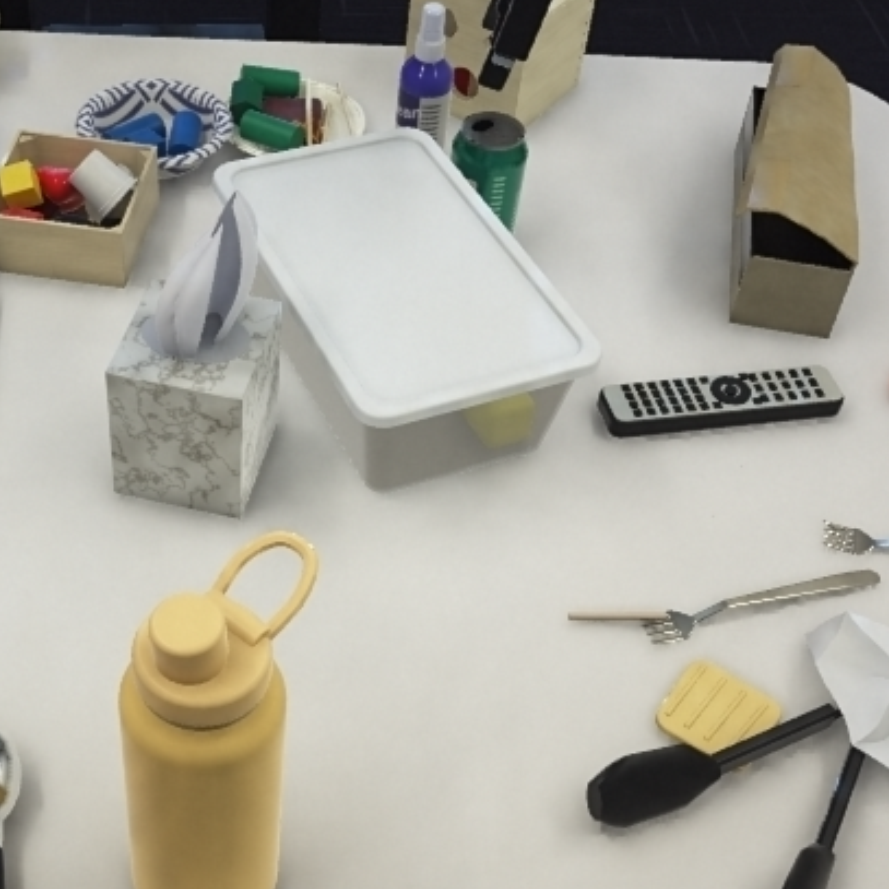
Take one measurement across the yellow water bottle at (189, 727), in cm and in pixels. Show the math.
Physical size ≈ 8.6 cm
Edge pixels: (120, 718), (283, 740)
Size in the image = √((283 - 120)² + (740 - 718)²) = 164 px
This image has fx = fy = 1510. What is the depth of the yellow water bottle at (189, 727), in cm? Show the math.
Depth = focal length × physical size / size in the image = 1510 × 8.6 / 164 = 79.2 cm
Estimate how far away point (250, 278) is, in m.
1.045
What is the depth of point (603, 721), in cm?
102.0
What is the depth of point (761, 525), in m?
1.149
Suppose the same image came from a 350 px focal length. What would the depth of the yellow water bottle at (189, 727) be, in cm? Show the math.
Depth = focal length × physical size / size in the image = 350 × 8.6 / 164 = 18.4 cm
